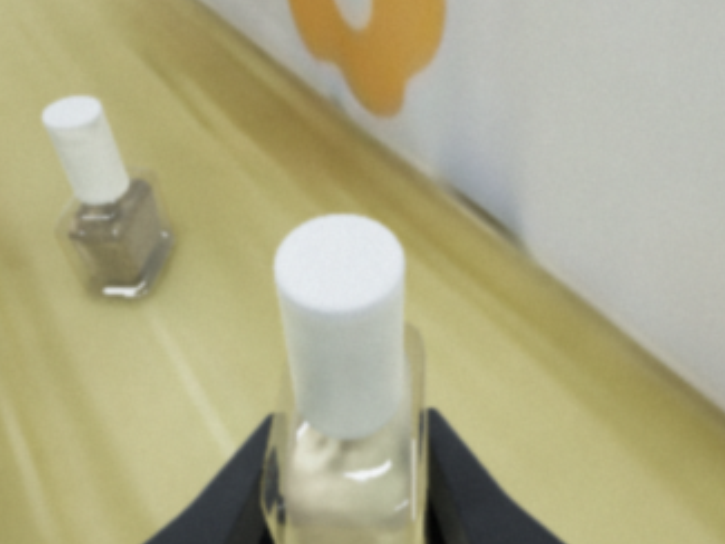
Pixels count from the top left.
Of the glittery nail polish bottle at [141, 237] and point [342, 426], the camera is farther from the glittery nail polish bottle at [141, 237].
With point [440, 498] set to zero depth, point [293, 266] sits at -2.1 cm.
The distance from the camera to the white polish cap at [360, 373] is 7.3 cm.
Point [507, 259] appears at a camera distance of 22.2 cm.
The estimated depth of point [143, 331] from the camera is 20.1 cm.
